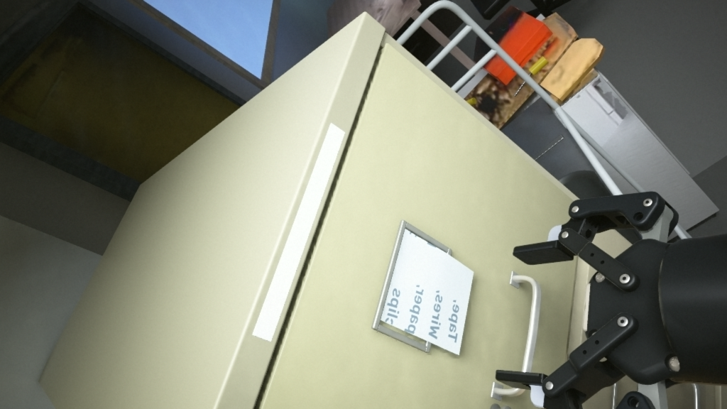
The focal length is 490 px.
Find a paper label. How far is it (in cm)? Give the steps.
Location: (418, 277)
Edges: (419, 337), (443, 251)
Size in pixels = √((443 − 419)² + (337 − 251)²) = 89 px
Physical size ≈ 7.0 cm
Distance = focal length × physical size ÷ size in pixels = 490 × 7.0 ÷ 89 = 38.5 cm
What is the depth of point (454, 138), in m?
0.425
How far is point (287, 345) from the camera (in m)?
0.298
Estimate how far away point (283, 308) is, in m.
0.300
